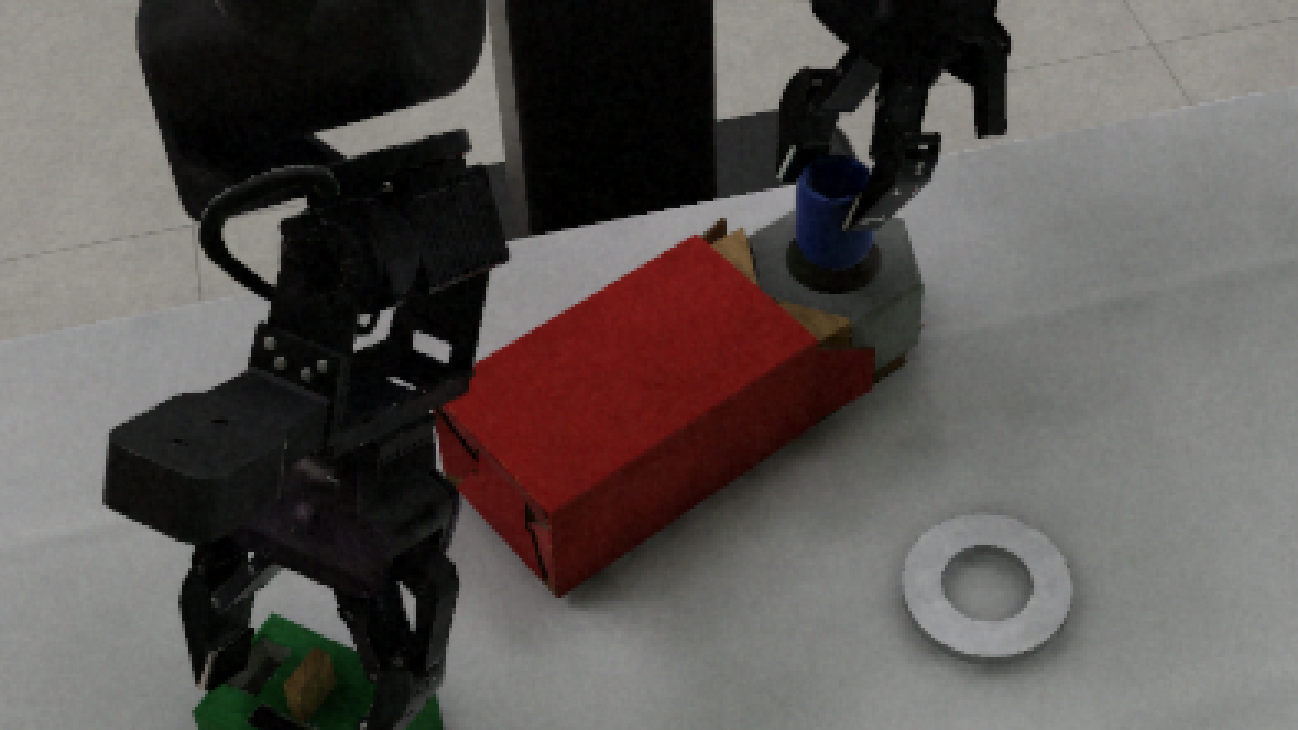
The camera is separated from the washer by 94 centimetres.
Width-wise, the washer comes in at 8 centimetres.
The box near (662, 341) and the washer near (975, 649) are 21 centimetres apart.
